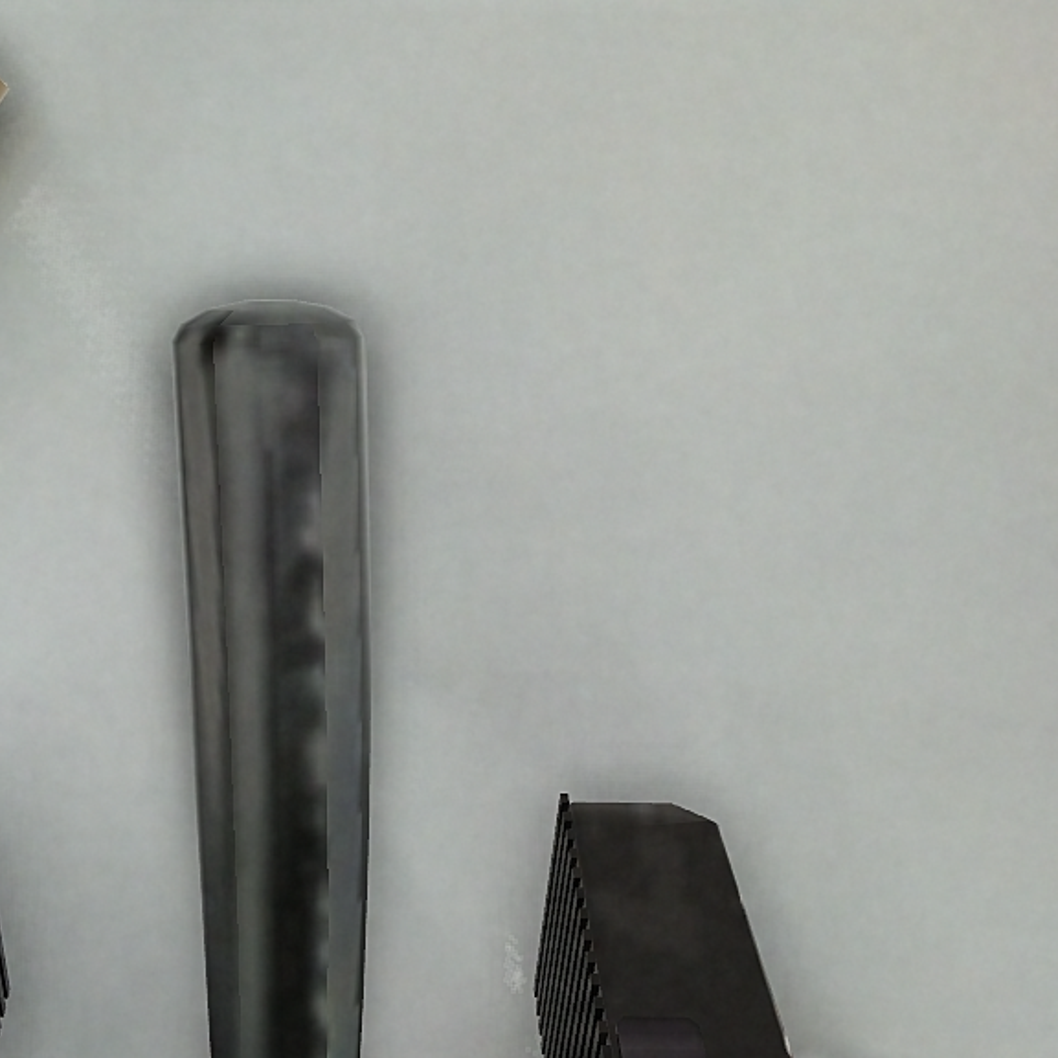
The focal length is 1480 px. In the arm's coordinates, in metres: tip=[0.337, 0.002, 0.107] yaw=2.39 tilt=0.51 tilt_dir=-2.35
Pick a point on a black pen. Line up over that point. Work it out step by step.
Black pen: pixel (285, 379)
Going straight down, the gripper lands at: (277, 826)
Error right in the picture ≈ 0.000 m
Error up in the picture ≈ 0.030 m
Picture right, in the arm's axes = (cos(yaw), sin(yaw)) = (cos(2.39), sin(2.39)) = (-0.731, 0.683)
Picture up, in the arm's axes = (-sin(yaw), cos(yaw)) = (-0.683, -0.731)
Move = error right * picture right + error up * picture up = 0.000 * (-0.731, 0.683) + 0.030 * (-0.683, -0.731) = (-0.020, -0.022) m
Target = tip + move = (0.337, 0.002) + (-0.020, -0.022) = (0.317, -0.020) m
Length of the move = sqrt((-0.020)^2 + (-0.022)^2) = 0.030 m
Lined up already (within 0.02 m)? 0.030 >= 0.02, so no
